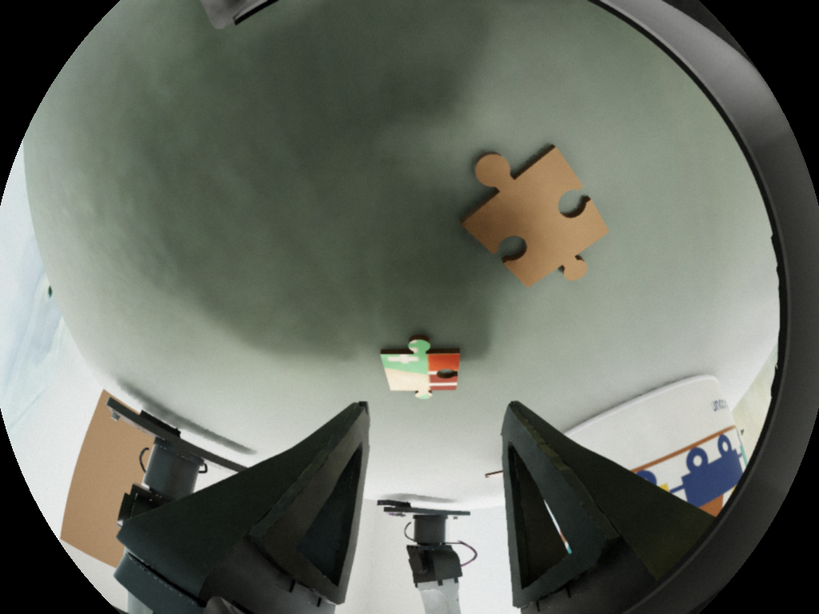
- the point at (593, 438) distance from fingertips: 0.145 m
- fingertip-to-point at (617, 448) lateral offset: Right 0.124 m
- sideways and up-down TCP shift to the point at (614, 457): Right 0.122 m; down 0.073 m
- Own-frame vertical end effector shift toward the point at (617, 448): Down
